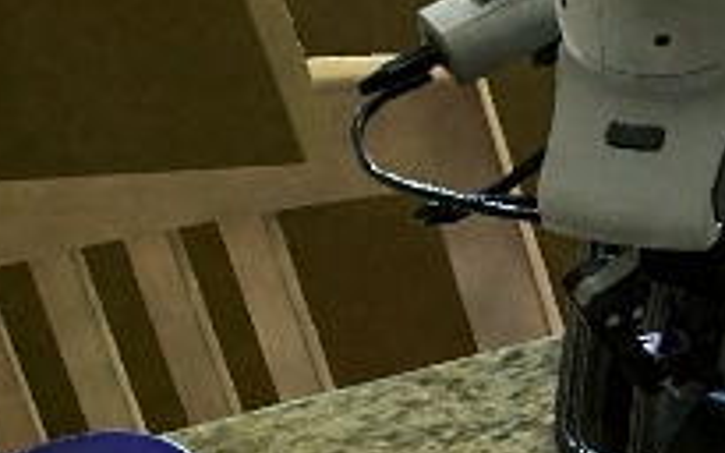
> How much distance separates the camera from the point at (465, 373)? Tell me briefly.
2.02 m.
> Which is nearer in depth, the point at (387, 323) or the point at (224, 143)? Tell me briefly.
The point at (224, 143), I think.
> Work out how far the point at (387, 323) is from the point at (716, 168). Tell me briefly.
Around 1.33 m.
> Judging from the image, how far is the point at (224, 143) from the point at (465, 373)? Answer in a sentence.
It comes to 0.74 m.
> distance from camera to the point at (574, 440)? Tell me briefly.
Somewhere near 1.89 m.
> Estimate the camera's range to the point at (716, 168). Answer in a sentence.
Its depth is about 1.69 m.
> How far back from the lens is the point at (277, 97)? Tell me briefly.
Maybe 1.27 m.
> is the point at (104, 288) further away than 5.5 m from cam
No
